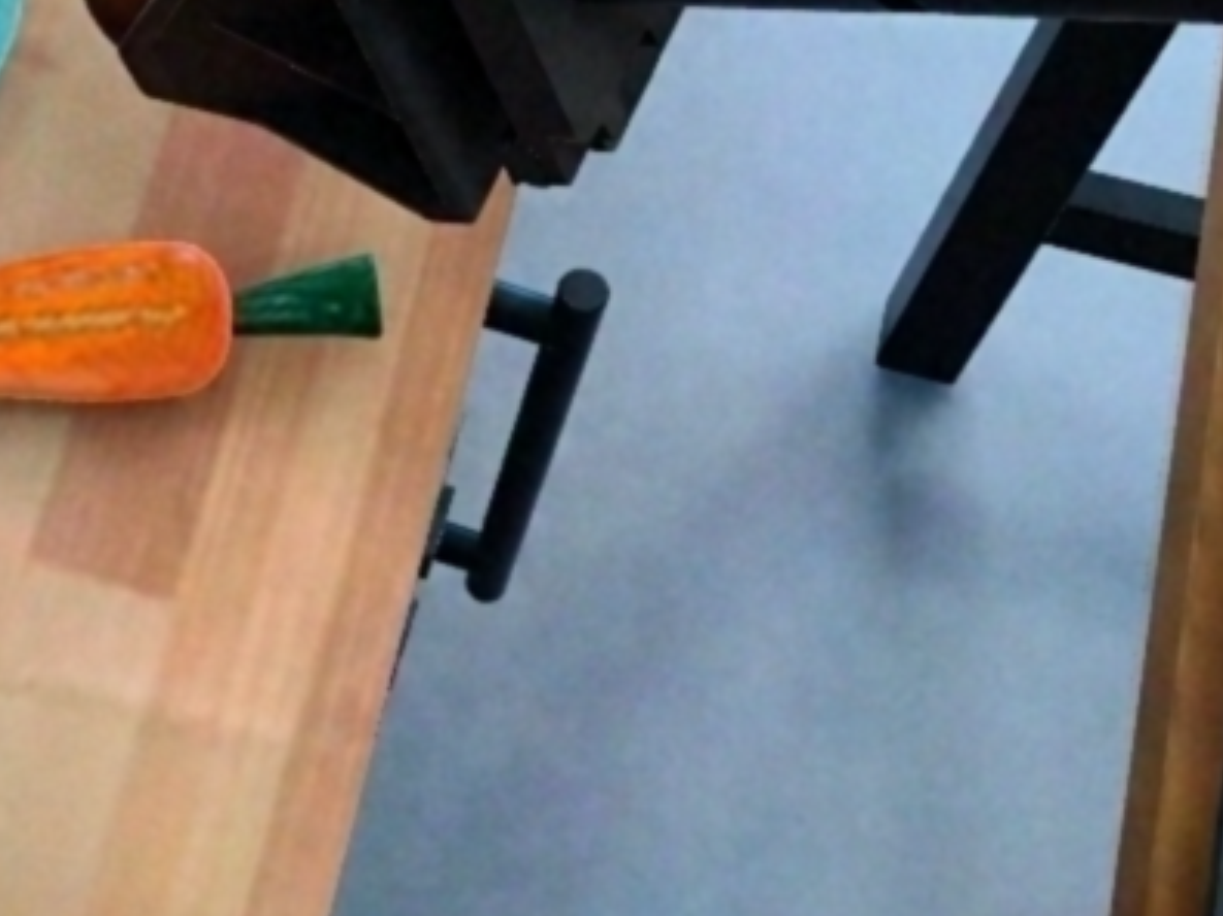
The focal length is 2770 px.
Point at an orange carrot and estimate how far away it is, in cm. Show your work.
Location: (159, 338)
Opposite edges: (56, 251), (66, 398)
Apparent size = √((66 - 56)² + (398 - 251)²) = 147 px
Actual size ≈ 2.9 cm
Distance from the camera = focal length · actual size / apparent size = 2770 · 2.9 / 147 = 54.6 cm
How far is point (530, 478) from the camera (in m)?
0.820
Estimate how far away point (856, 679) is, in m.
1.118
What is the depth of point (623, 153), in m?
1.221
